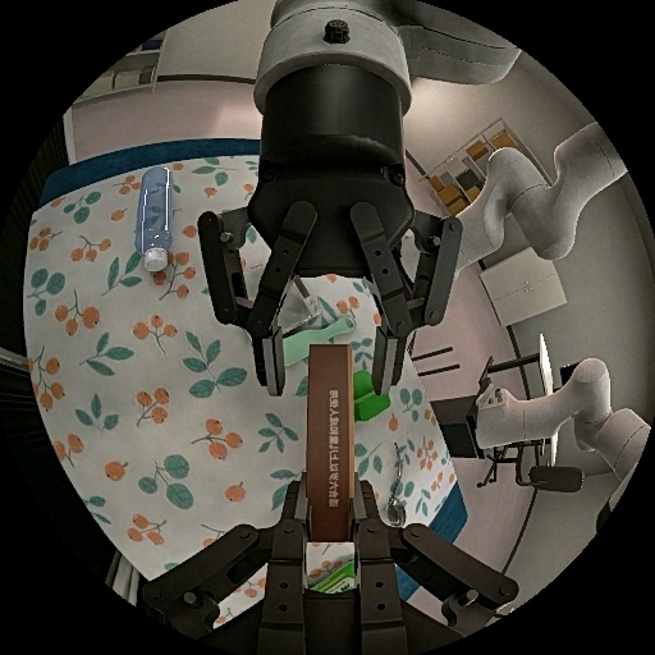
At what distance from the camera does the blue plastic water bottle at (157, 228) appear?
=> 21.6 cm.
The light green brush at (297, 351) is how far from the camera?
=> 30.3 cm.
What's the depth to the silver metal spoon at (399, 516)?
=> 30.1 cm.
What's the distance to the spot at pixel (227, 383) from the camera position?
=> 26.5 cm.
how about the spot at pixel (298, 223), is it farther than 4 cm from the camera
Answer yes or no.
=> Yes.
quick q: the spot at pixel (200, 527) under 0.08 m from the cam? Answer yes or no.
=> No.
